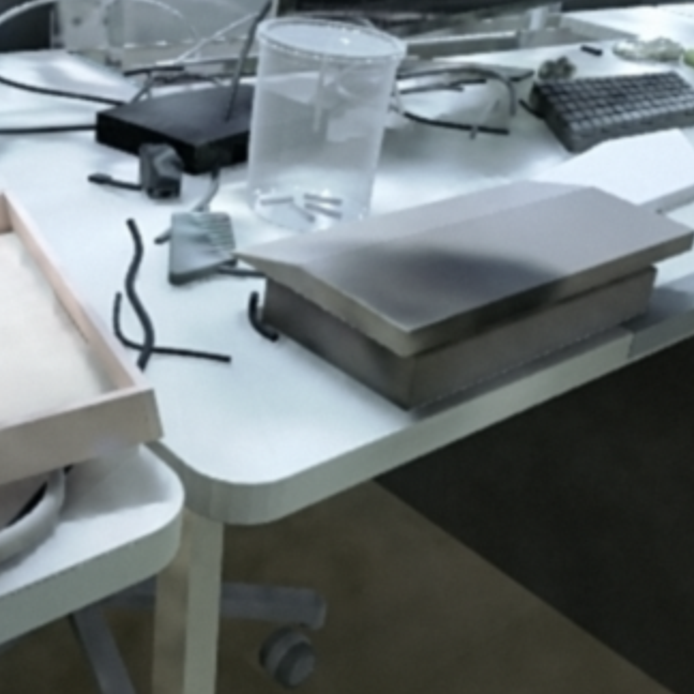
The clear plastic container located at (300, 148) — depth? Measure in inches.
Answer: 30.0 in
Can you tell how far the flat rectangular slab located at (442, 285) is from the camera? Measure in inches.
Answer: 24.4 in
Can you tell me which is farther away, the rectangular block located at (378, 367) or the point at (566, 255)?
Answer: The point at (566, 255)
How far away from the viewer does the point at (159, 388) sit? Measure in inches.
Answer: 22.7 in
i need the depth for the point at (427, 48)
Measure in inches.
Answer: 61.7 in
So how far away from us is the point at (401, 581) in this picture? Measure in inches.
Answer: 62.5 in
Guess how far the point at (339, 427) is from the lens. Measure in inches.
Answer: 22.5 in
Roughly how far is the flat rectangular slab located at (442, 285) from the rectangular block located at (378, 367) in the actual scene? Measure in inches.
Answer: 2.5 in
